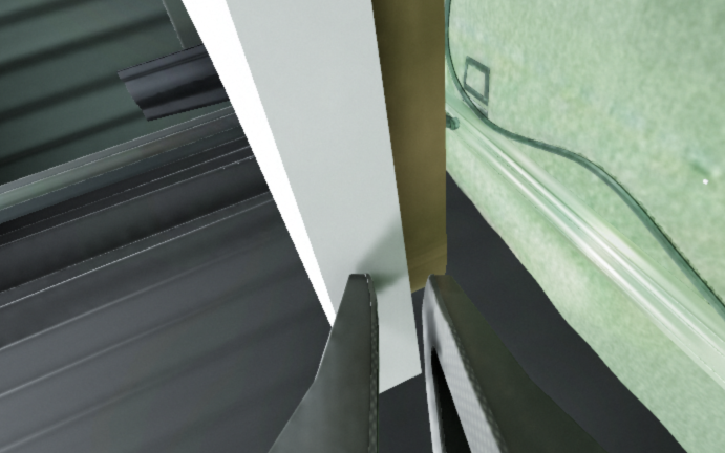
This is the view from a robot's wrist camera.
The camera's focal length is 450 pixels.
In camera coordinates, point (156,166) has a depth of 127.4 centimetres.
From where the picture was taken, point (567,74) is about 81.9 centimetres away.
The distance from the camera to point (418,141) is 10.4 centimetres.
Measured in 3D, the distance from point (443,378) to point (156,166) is 134.8 centimetres.
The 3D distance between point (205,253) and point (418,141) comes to 135.8 centimetres.
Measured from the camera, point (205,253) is 136.3 centimetres away.
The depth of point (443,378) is 8.7 centimetres.
